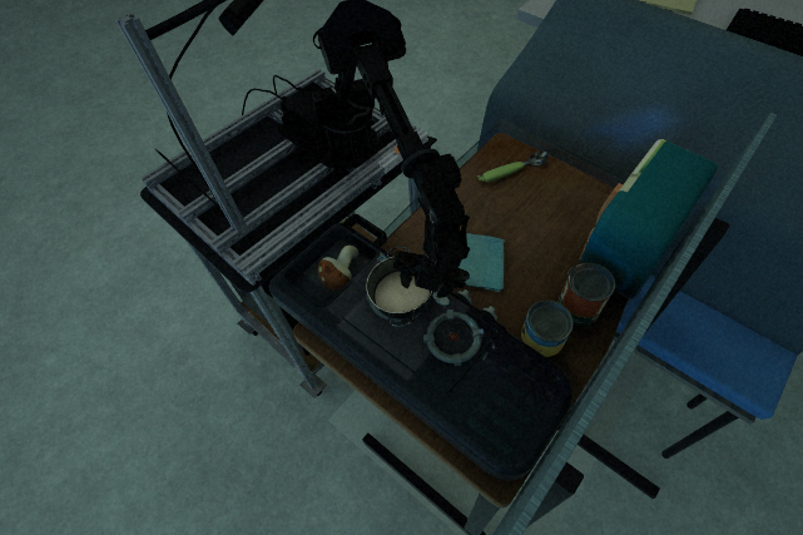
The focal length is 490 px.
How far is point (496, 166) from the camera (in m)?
0.953
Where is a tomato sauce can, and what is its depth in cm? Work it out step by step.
Pixel: (579, 315)
Edge pixels: (560, 295), (598, 314)
Size in pixels = sqrt((598 - 560)^2 + (314 - 295)^2) = 42 px
True size: about 6.2 cm
Depth = focal length * true size / size in pixels = 490 * 6.2 / 42 = 72.3 cm
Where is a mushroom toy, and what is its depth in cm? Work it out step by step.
Pixel: (338, 268)
Edge pixels: (323, 283), (356, 249)
Size in pixels = sqrt((356 - 323)^2 + (283 - 249)^2) = 47 px
True size: about 7.9 cm
Depth = focal length * true size / size in pixels = 490 * 7.9 / 47 = 82.4 cm
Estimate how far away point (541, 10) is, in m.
1.207
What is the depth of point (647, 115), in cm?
94.3
